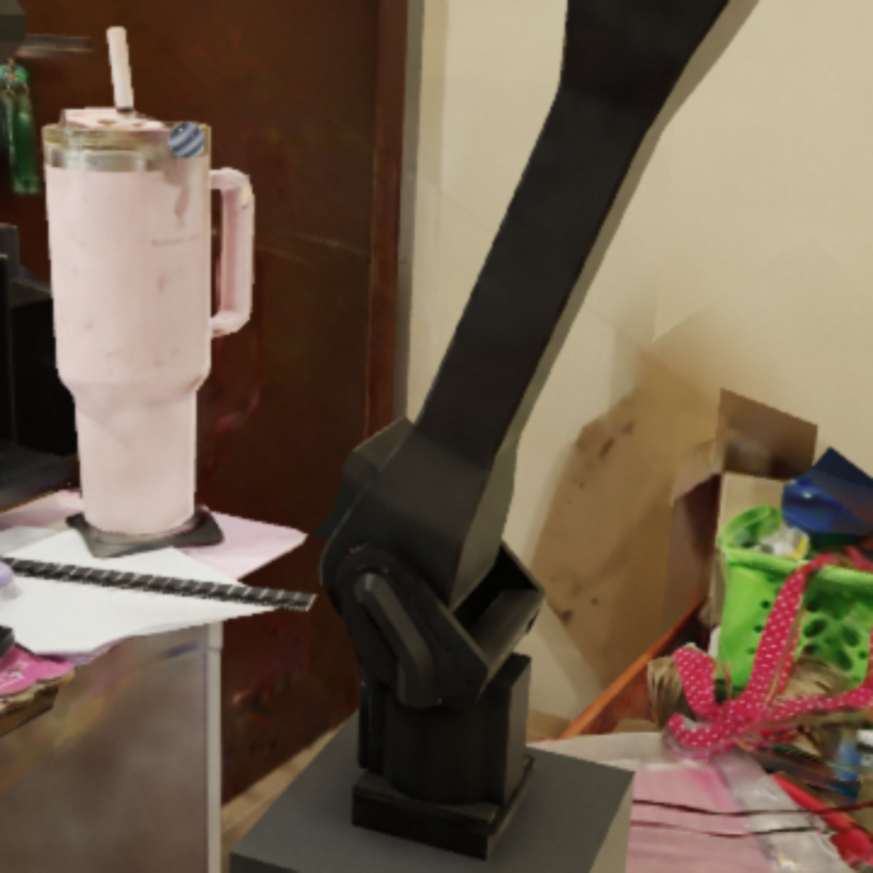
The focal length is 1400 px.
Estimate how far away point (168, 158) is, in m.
0.82
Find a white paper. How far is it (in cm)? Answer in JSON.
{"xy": [88, 619], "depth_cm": 78.9}
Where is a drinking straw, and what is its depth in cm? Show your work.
Pixel: (115, 37)
Edges: (116, 29), (126, 120)
Apparent size = √((126 − 116)² + (120 − 29)²) = 92 px
Real size ≈ 5.4 cm
Distance from the camera = focal length × real size ÷ apparent size = 1400 × 5.4 ÷ 92 = 82.2 cm
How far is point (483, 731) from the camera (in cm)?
57.8
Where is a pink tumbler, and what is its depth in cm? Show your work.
Pixel: (100, 192)
Edges: (143, 114), (172, 528)
Apparent size = √((172 − 143)² + (528 − 114)²) = 415 px
Real size ≈ 25.8 cm
Distance from the camera = focal length × real size ÷ apparent size = 1400 × 25.8 ÷ 415 = 87.0 cm
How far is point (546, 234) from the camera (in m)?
0.51
